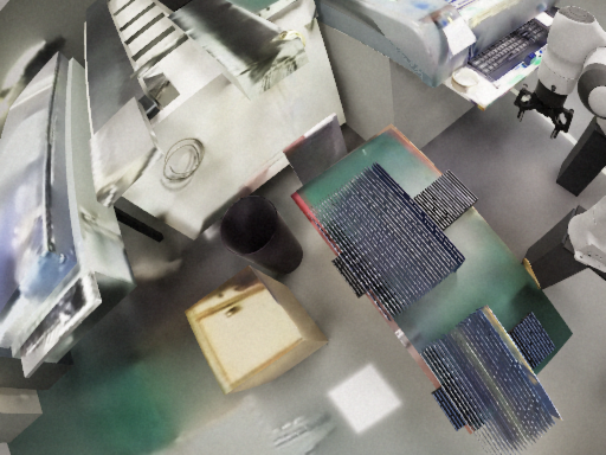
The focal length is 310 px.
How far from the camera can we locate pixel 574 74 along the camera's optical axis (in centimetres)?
38.2

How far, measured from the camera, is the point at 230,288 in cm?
104.3

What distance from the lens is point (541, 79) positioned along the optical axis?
0.454m

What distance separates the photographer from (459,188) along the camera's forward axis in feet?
2.838

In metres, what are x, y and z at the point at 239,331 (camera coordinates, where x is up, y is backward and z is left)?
(-0.341, -0.978, 0.208)

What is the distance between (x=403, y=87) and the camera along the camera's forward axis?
3.140ft

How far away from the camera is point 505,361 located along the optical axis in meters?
0.580

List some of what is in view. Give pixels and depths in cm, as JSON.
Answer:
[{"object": "white ledge", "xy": [491, 94], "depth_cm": 71.2}, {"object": "black bin", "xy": [272, 243], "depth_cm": 108.7}, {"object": "carton", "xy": [233, 325], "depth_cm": 99.1}]

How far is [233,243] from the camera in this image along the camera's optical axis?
1207 mm

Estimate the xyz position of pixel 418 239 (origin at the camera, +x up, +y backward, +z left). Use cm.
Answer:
(-3.2, -76.8, -29.7)

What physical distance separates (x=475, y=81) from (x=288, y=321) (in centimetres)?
91.9

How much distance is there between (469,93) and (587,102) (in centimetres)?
42.8

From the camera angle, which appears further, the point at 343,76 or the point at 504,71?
the point at 343,76

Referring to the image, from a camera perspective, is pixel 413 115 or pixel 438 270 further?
pixel 413 115

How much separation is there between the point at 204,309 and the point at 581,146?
1.664 m

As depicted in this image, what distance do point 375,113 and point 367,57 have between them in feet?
0.952

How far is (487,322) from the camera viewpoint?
63.7cm

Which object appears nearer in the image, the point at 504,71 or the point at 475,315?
the point at 475,315
